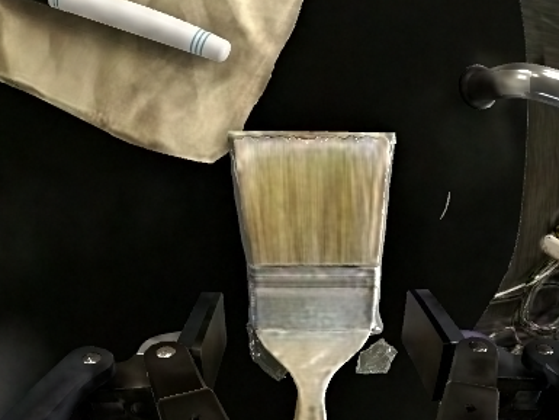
1. The marker pen at (x=174, y=31) is less than 6.8 cm from camera, true?
No.
2. Estimate the camera's range to the paint brush at (x=336, y=186). I need it in centimeters.
13.7 cm.
3. What's the depth of the surface at (x=384, y=79) in this frame? I need it in centimeters.
13.8 cm.
4. Length of the straight line joining the marker pen at (x=174, y=31) and the paint brush at (x=336, y=186)? I need it in centimeters.
8.3 cm.
